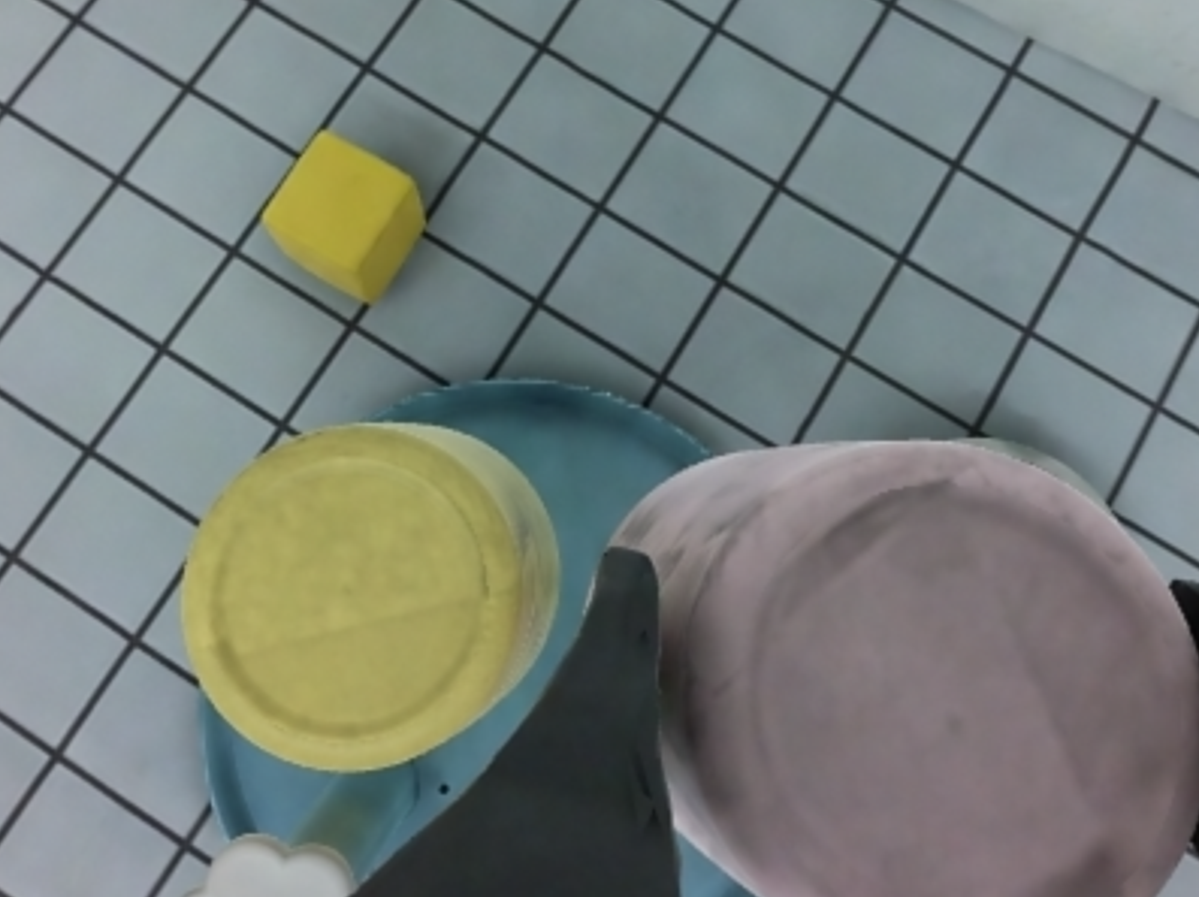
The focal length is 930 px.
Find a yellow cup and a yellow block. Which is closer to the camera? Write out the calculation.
Yellow cup: pixel (369, 653), depth ≈ 15.3 cm
Yellow block: pixel (327, 234), depth ≈ 27.4 cm
Comparison: 15.3 < 27.4
Closer to the camera: yellow cup
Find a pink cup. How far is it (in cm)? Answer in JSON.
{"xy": [986, 699], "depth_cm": 10.0}
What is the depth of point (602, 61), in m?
0.323
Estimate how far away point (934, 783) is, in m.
0.098
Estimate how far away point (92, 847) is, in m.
0.274
